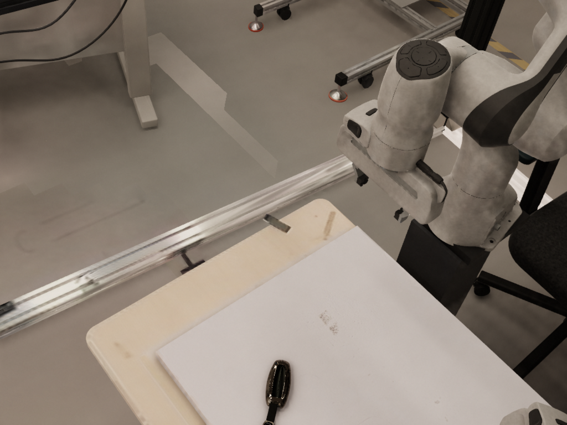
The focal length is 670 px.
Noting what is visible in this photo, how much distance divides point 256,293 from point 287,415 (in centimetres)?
25.4

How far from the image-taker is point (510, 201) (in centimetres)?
139.5

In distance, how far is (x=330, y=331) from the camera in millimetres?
1258

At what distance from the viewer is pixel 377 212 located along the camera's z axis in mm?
2307

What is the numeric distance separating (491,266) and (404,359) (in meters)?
1.075

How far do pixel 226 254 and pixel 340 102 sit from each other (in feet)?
4.701

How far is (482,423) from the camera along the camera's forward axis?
116.7cm

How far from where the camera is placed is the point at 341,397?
3.851 ft

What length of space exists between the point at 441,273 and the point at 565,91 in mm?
500

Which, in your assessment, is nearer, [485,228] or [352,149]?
[352,149]

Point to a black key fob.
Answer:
[274,391]

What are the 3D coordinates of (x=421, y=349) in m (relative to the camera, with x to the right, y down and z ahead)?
(0.259, 0.257, 1.250)

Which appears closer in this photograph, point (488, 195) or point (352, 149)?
point (352, 149)

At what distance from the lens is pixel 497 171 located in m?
1.246

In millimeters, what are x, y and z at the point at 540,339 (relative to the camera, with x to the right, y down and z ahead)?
(785, 388, 2034)

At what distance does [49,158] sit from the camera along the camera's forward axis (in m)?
2.330

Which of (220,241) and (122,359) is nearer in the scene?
(122,359)

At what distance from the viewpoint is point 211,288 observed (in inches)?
51.93
